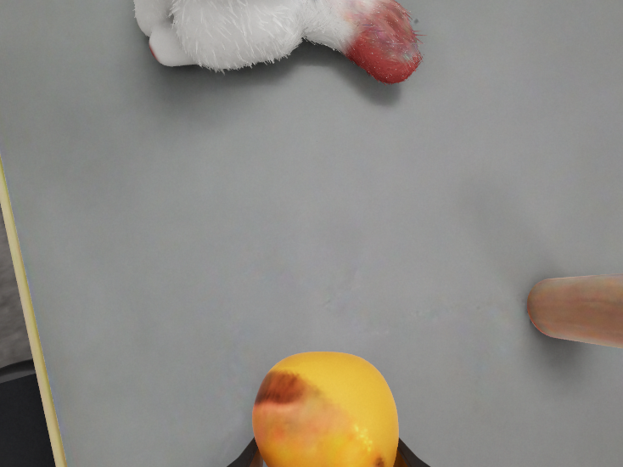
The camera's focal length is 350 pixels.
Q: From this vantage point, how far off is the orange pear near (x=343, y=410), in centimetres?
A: ~14.3cm
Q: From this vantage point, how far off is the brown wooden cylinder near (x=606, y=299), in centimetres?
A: ~19.4cm
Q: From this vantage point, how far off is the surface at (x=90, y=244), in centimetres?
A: ~26.0cm
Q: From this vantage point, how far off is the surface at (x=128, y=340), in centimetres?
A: ~24.9cm
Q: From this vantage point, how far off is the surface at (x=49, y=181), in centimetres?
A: ~26.8cm
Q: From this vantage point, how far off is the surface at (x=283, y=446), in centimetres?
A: ~14.4cm
